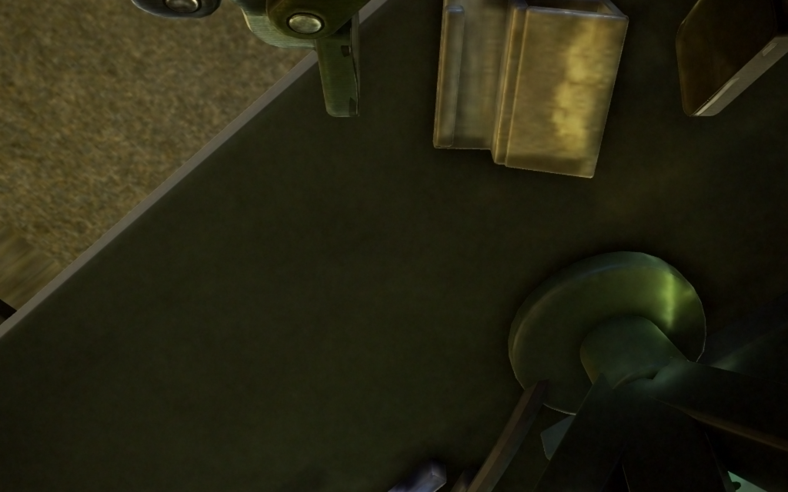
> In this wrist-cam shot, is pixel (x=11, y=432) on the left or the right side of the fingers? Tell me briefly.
To reach pixel (x=11, y=432), the hand has to go left.
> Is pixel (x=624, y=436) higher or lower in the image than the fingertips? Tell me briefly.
Pixel (x=624, y=436) is lower in the image.
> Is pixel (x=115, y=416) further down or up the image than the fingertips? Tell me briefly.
Pixel (x=115, y=416) is further down in the image.
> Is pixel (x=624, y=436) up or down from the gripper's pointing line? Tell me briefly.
Shift down.
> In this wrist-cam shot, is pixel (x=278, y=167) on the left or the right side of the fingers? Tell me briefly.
To reach pixel (x=278, y=167), the hand has to go left.
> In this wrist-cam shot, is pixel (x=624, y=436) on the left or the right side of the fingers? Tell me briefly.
To reach pixel (x=624, y=436), the hand has to go right.
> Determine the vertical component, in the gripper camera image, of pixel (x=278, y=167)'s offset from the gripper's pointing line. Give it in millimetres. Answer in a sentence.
In the eye-in-hand camera, the up/down gap between the gripper's aim and pixel (x=278, y=167) is 3 millimeters down.
